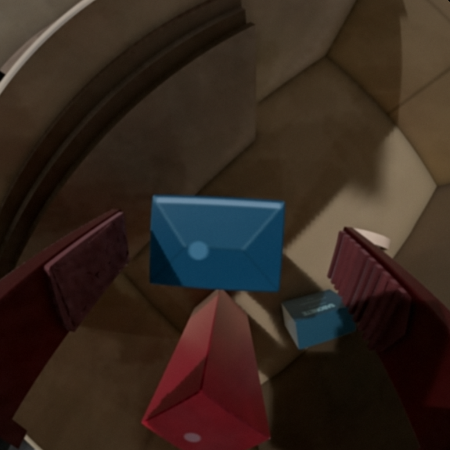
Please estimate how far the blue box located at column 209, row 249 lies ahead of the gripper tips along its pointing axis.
0.7 centimeters
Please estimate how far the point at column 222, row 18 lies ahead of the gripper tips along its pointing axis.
5.3 centimeters
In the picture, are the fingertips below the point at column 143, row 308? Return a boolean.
false
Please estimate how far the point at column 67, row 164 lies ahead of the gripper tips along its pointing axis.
2.8 centimeters
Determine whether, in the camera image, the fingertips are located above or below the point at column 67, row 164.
below
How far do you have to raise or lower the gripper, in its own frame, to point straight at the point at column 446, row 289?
7.1 centimeters down
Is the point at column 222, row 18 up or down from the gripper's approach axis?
up
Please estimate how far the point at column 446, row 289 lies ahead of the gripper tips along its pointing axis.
4.8 centimeters
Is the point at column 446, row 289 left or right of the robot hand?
right
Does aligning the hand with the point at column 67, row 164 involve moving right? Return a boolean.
false
